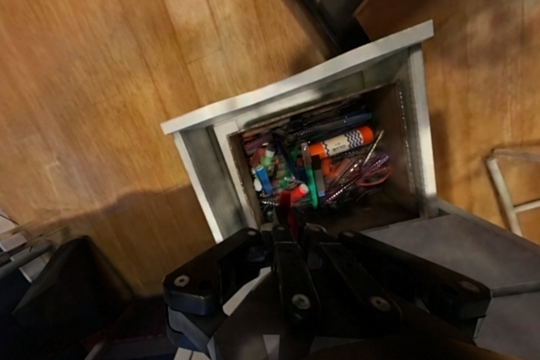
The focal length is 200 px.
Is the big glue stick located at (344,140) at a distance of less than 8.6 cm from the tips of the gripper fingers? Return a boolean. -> false
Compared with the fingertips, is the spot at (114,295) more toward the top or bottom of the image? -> bottom
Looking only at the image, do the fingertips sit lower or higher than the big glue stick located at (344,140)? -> lower
